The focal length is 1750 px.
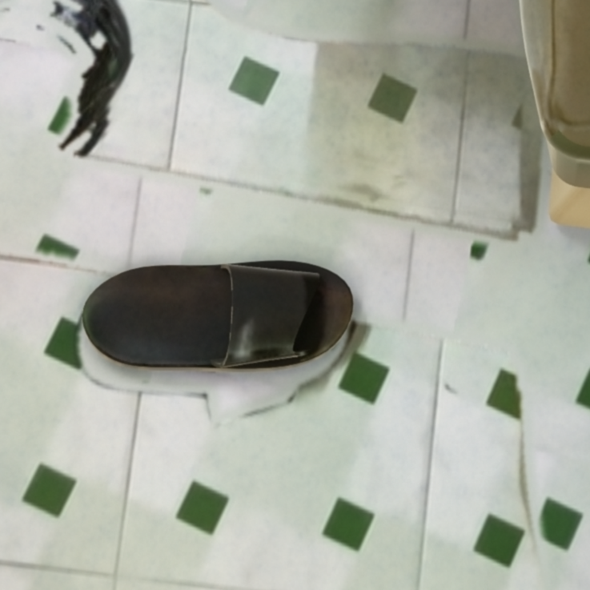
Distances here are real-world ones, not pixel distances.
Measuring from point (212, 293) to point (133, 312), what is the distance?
86 mm

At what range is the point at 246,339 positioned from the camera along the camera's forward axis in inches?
71.11

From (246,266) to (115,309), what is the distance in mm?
145

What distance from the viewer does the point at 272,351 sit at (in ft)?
5.96

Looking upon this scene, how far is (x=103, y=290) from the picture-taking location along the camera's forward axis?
6.072ft

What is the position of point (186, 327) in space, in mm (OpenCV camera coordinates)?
(-115, 35, 1845)

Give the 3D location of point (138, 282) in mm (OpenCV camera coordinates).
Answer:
(-165, -13, 1851)

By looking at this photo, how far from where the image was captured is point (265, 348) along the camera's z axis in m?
1.81

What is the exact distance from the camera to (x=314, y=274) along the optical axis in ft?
6.07

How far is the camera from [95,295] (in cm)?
185.0

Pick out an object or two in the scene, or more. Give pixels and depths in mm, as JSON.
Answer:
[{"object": "dark slipper", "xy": [292, 321], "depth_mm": 1817}]

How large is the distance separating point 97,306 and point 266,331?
0.606ft

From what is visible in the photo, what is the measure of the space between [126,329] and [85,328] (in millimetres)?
43

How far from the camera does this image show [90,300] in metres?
1.85

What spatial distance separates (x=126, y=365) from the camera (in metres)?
1.84
